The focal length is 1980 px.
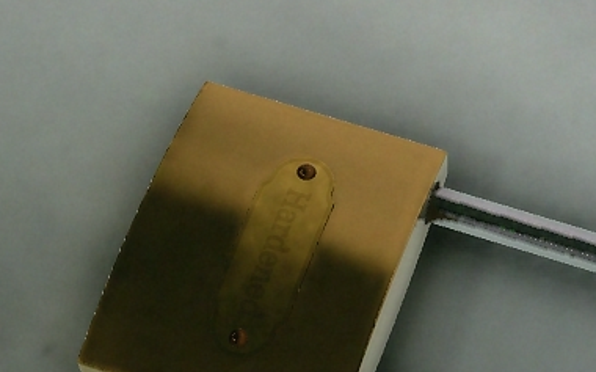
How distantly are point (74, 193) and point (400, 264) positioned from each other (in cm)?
6.4

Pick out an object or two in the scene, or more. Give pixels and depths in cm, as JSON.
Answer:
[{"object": "brass padlock", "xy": [259, 198], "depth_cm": 33.1}]

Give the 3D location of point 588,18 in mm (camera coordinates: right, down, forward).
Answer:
(54, -31, 364)

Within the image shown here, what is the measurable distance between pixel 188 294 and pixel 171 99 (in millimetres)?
50

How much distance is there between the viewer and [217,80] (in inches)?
14.28

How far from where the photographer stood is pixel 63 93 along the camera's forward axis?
36.3 centimetres

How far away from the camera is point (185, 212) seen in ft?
1.085

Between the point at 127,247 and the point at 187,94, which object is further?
the point at 187,94

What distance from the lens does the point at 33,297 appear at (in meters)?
0.344

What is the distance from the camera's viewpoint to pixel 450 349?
1.096 feet

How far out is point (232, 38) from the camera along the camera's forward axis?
14.44 inches

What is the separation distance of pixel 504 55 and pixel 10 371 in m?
0.106

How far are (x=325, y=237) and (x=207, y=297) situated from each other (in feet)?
0.072

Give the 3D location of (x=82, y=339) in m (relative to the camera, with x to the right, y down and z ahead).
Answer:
(-0.037, 0.026, 0.339)

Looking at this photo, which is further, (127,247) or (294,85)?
(294,85)

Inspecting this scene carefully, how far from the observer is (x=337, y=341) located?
0.319 meters

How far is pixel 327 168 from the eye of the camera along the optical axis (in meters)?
0.334
